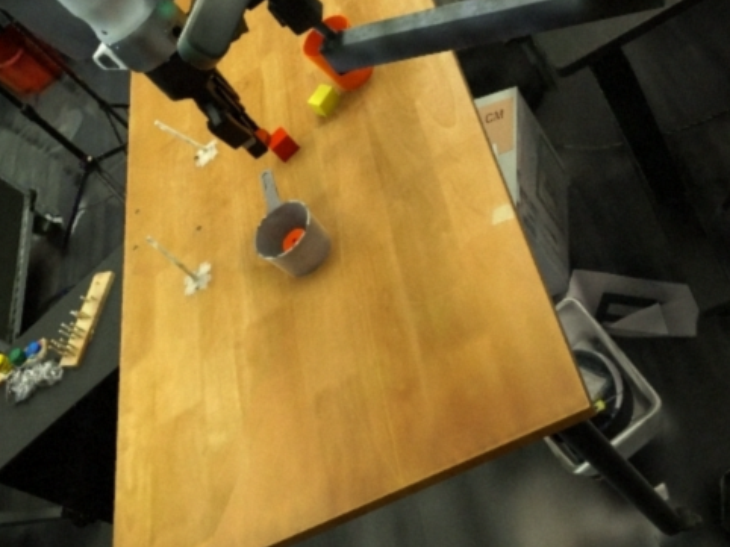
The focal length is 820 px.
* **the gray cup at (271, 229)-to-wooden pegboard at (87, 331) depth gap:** 61.1 cm
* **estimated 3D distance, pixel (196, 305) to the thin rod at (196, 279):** 4.0 cm
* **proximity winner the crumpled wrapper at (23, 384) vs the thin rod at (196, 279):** The thin rod
